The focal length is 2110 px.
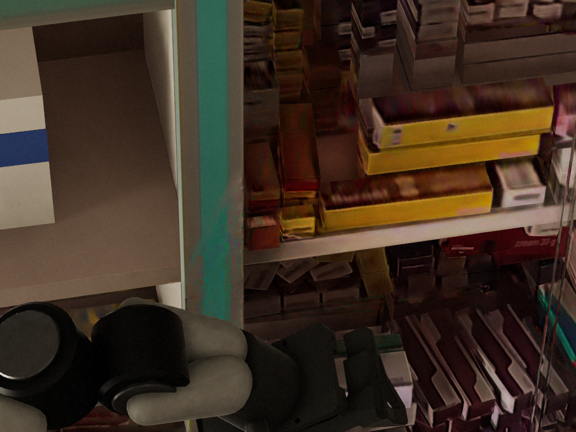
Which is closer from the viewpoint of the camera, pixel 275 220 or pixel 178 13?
pixel 178 13

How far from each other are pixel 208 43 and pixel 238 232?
194 millimetres

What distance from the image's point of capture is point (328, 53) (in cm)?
167.2

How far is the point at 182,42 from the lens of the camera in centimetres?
140.9

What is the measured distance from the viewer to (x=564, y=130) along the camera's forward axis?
165.8 centimetres

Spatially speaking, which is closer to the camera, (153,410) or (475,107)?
(153,410)

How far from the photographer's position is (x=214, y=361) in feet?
4.299

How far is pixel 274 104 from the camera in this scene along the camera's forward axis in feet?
5.324

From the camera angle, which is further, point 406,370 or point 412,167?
point 406,370

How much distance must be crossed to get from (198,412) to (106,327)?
7.8 centimetres

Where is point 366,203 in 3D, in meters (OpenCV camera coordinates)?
(0.061, -0.009, 1.628)

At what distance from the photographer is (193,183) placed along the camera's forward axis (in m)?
1.511

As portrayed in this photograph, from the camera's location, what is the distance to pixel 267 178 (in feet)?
5.283

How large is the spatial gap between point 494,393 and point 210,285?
1.210 ft

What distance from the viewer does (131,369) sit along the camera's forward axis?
50.15 inches

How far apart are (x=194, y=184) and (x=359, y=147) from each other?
0.200m

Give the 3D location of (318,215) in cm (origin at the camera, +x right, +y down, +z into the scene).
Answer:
(2.4, 0.0, 164.7)
